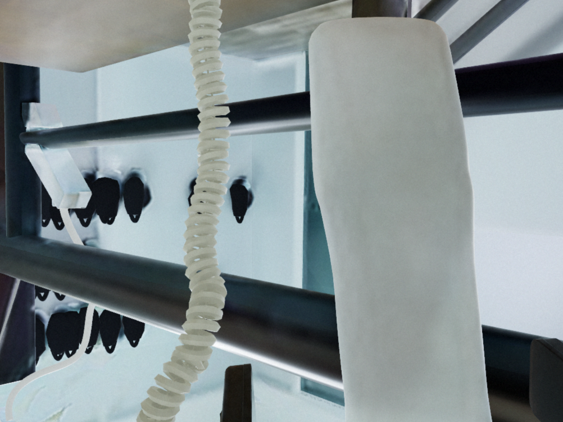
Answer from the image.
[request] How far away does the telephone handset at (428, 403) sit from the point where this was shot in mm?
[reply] 170 mm
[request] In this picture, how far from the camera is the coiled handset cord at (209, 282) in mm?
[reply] 213 mm
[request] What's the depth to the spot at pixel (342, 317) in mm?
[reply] 175 mm
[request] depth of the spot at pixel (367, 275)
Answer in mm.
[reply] 172 mm
